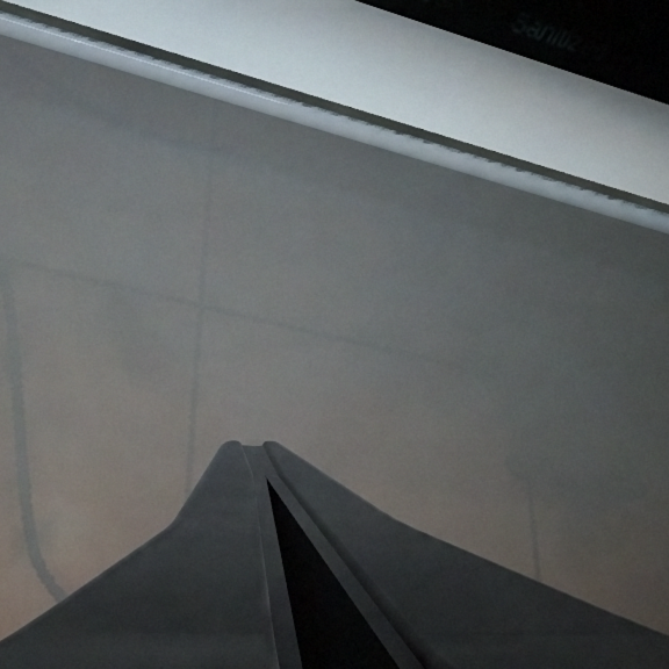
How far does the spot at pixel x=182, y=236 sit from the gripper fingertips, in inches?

2.7

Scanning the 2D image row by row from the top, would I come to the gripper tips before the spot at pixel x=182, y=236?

no

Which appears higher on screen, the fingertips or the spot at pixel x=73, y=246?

the spot at pixel x=73, y=246

